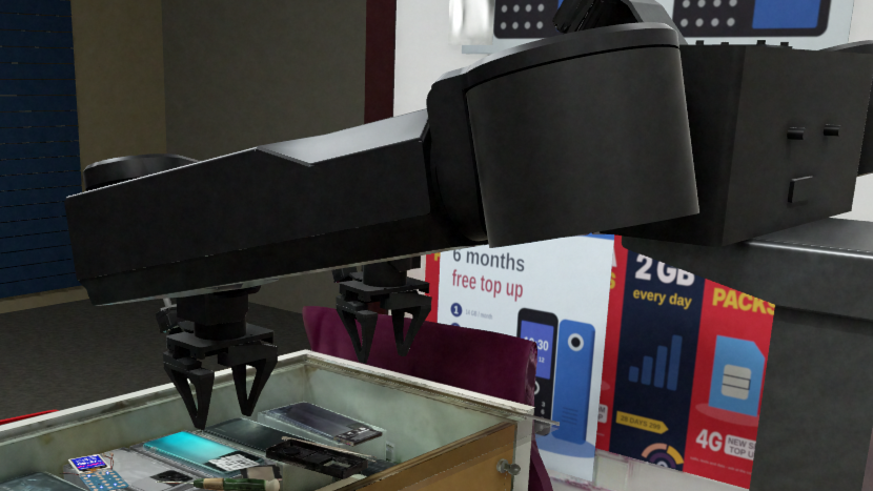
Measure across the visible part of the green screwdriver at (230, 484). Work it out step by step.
Real size ≈ 11.7 cm
Opposite edges: (170, 481), (279, 487)
Apparent size = sqrt((279 - 170)^2 + (487 - 481)^2) = 109 px
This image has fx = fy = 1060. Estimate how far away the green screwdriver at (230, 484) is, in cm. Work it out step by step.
Distance from the camera = focal length * real size / apparent size = 1060 * 11.7 / 109 = 113.8 cm
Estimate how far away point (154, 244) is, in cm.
75.7
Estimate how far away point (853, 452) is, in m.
0.67
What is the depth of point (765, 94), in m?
0.64
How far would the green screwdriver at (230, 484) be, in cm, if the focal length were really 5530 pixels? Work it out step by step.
Distance from the camera = focal length * real size / apparent size = 5530 * 11.7 / 109 = 593.6 cm
